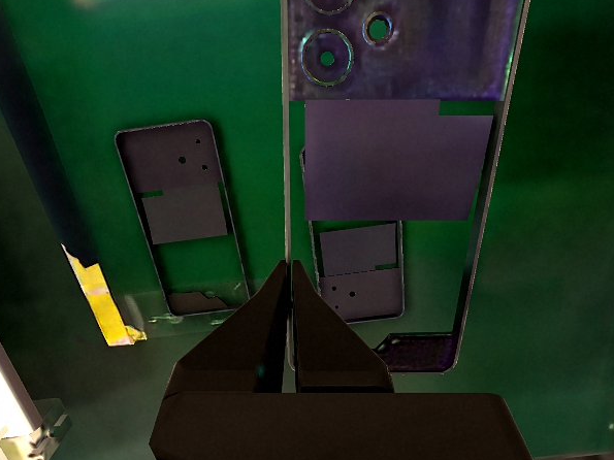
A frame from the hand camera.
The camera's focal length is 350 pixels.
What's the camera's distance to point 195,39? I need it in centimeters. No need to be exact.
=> Looks like 25 centimeters.
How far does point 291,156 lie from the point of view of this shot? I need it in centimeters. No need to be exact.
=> Point 291,156 sits about 28 centimeters away.
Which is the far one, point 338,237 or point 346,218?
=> Point 338,237, by depth.
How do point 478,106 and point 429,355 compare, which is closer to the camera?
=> Point 429,355 is nearer.
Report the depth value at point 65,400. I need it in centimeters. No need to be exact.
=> I'd say 37 centimeters.
